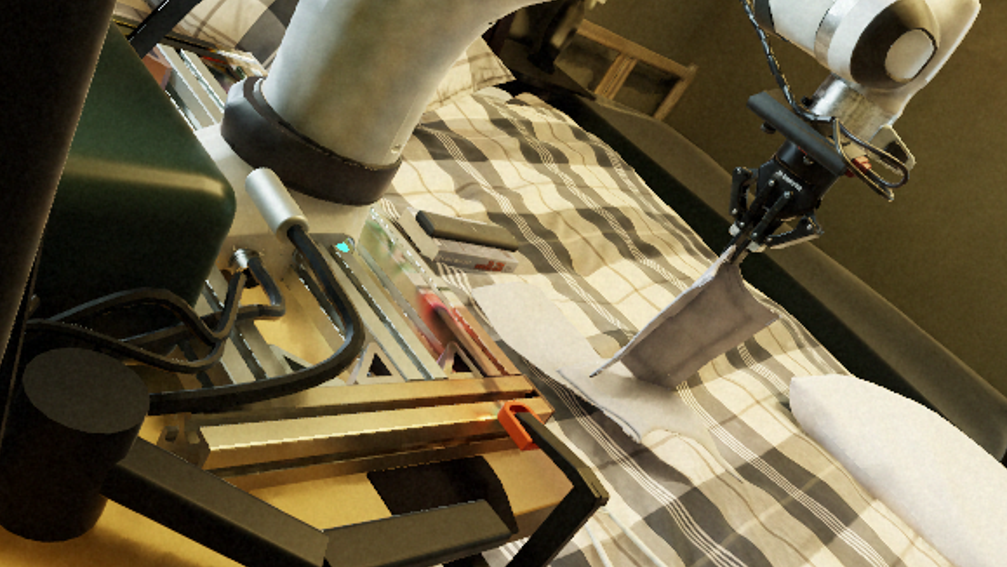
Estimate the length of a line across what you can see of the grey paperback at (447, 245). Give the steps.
Actual size: about 18.4 cm
Edges: (398, 222), (504, 273)
Size in pixels = sqrt((504 - 398)^2 + (273 - 222)^2) = 118 px
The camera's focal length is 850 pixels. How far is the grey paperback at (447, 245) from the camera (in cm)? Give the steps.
Distance from the camera = focal length * actual size / size in pixels = 850 * 18.4 / 118 = 132.5 cm
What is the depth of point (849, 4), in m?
0.813
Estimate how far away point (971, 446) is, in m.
1.533
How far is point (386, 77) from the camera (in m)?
0.551
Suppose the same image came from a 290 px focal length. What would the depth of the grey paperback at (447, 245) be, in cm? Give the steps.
Distance from the camera = focal length * actual size / size in pixels = 290 * 18.4 / 118 = 45.2 cm
